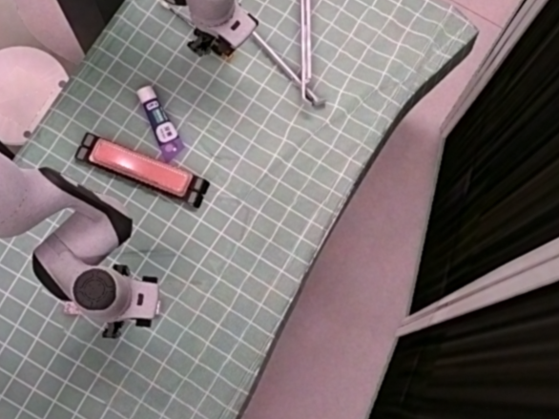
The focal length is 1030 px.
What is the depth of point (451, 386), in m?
1.73
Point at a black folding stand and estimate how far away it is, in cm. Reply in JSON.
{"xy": [192, 195], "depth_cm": 211.3}
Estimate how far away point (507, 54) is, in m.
2.23
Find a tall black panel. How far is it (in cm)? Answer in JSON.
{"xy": [483, 343], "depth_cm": 161.9}
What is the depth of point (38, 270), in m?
1.75
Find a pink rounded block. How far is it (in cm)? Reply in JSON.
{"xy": [130, 160], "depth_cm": 209.5}
